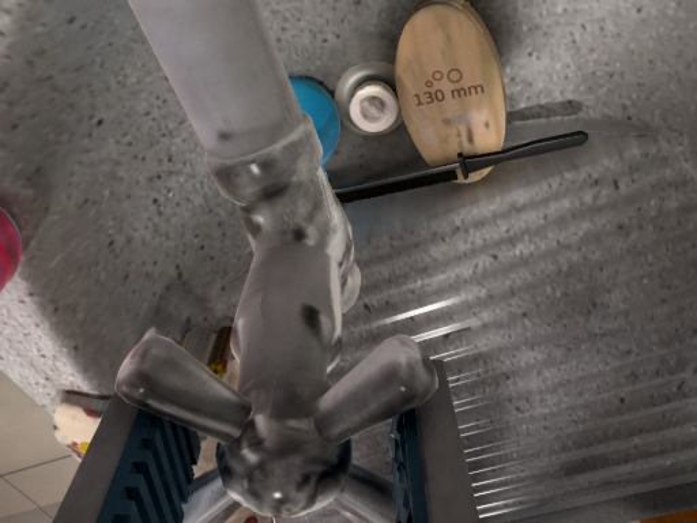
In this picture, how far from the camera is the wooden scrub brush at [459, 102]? about 38.0 cm
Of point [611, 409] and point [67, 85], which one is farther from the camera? point [611, 409]
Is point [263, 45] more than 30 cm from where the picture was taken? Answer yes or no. no
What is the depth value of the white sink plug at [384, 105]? about 41.7 cm
